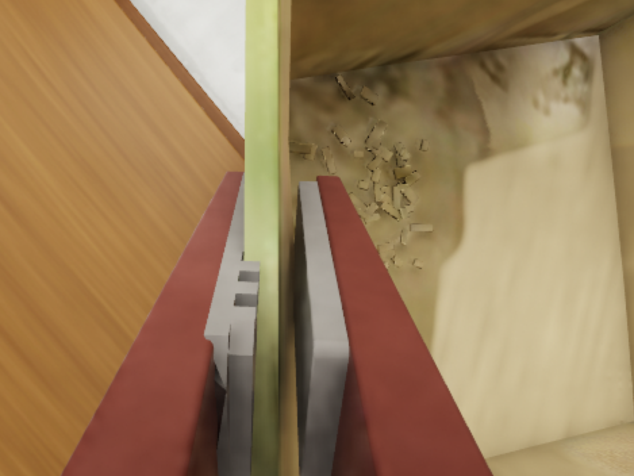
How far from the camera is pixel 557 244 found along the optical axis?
25.1cm

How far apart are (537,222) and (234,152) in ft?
0.570

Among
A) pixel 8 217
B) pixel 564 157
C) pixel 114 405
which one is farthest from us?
pixel 564 157

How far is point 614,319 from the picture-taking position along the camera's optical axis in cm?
25.8

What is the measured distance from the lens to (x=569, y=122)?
25.4 centimetres

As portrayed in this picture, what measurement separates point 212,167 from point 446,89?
0.136 metres

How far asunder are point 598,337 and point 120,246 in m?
0.271

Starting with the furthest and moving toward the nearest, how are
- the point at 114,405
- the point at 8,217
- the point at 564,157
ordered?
the point at 564,157 > the point at 8,217 > the point at 114,405

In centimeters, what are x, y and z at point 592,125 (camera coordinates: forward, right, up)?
(25.7, 15.1, 6.2)

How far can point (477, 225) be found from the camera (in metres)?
0.241

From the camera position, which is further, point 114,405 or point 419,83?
point 419,83

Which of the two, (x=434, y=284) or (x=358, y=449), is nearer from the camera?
(x=358, y=449)

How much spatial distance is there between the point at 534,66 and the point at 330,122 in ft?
0.390

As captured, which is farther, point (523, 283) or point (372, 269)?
point (523, 283)

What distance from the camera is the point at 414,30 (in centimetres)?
19.9

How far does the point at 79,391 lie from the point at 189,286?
0.244 m

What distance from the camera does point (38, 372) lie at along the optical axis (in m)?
0.233

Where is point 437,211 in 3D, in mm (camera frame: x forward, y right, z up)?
(235, 62, 14)

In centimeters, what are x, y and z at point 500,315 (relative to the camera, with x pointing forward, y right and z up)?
(24.3, 9.7, -4.1)

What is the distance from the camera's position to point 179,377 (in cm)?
3.1

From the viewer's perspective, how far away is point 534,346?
24.7 cm

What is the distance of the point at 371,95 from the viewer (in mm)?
225

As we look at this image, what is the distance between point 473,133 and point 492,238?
0.057 meters
